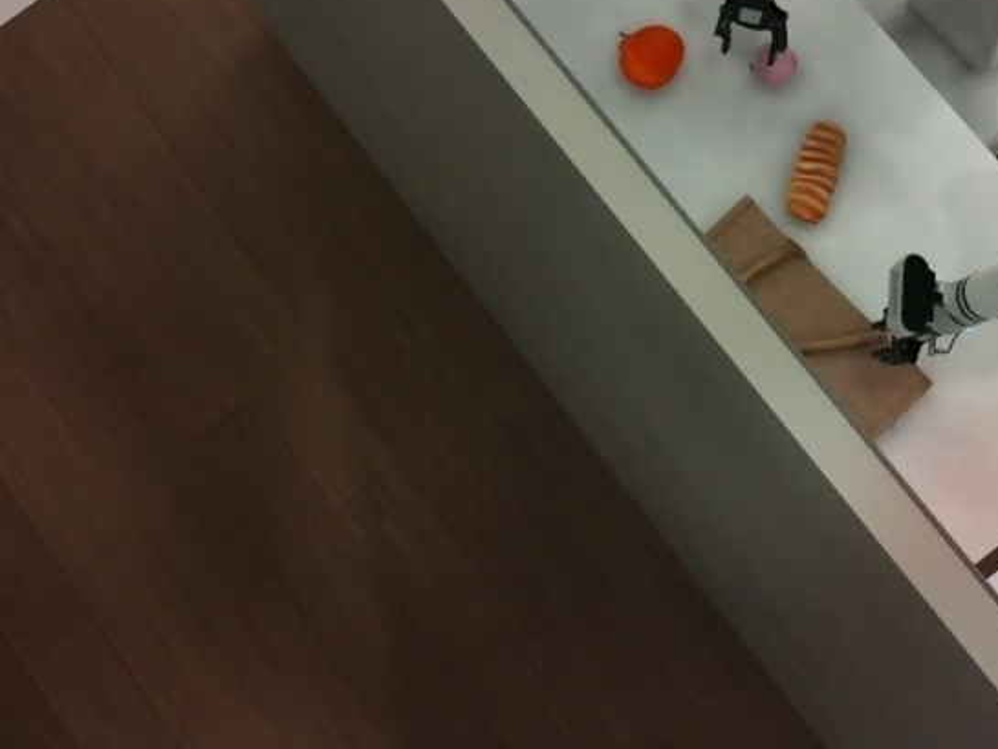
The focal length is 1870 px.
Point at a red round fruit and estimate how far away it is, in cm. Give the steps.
Position in the image: (652, 50)
Opposite edges: (618, 57), (683, 57)
Apparent size = 683 - 618 = 65 px
Actual size: about 9.2 cm
Depth = focal length * actual size / apparent size = 1870 * 9.2 / 65 = 264.7 cm
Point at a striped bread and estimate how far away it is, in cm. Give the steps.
Position in the image: (813, 174)
Opposite edges: (802, 221), (830, 123)
Apparent size = sqrt((830 - 802)^2 + (221 - 123)^2) = 102 px
Actual size: about 14.7 cm
Depth = focal length * actual size / apparent size = 1870 * 14.7 / 102 = 269.5 cm
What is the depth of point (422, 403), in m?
3.368
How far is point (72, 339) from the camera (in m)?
3.454
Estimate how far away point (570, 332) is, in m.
2.088
